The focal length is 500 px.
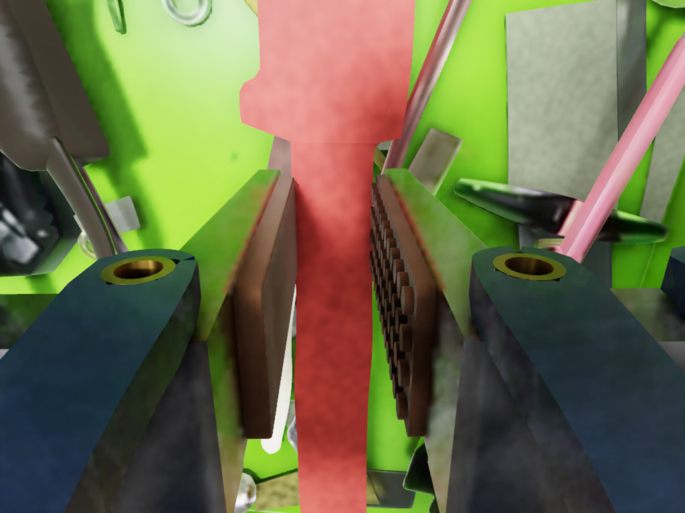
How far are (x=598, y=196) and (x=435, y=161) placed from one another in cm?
4.4

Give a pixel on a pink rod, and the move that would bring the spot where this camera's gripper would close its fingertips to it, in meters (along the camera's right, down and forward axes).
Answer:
[593,207], offset (0.063, -0.005, 0.019)

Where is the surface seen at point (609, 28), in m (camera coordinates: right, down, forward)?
(0.069, -0.060, 0.131)

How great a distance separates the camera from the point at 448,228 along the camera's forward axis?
0.07 m

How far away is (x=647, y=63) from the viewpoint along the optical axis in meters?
0.14

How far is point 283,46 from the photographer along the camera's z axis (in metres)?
0.09

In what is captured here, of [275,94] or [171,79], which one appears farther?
[171,79]

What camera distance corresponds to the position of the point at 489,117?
5.55 inches

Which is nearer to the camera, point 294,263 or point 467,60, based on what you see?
point 294,263

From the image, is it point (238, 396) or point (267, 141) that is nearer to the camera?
point (238, 396)

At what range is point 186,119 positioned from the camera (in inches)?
5.51

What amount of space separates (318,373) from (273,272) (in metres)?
0.06

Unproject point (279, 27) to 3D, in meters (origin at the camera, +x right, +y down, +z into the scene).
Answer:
(-0.011, -0.040, 0.089)

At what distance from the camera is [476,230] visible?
153 mm

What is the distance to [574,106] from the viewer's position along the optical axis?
0.14m

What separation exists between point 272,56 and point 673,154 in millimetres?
120

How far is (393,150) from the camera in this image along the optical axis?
13.3 cm
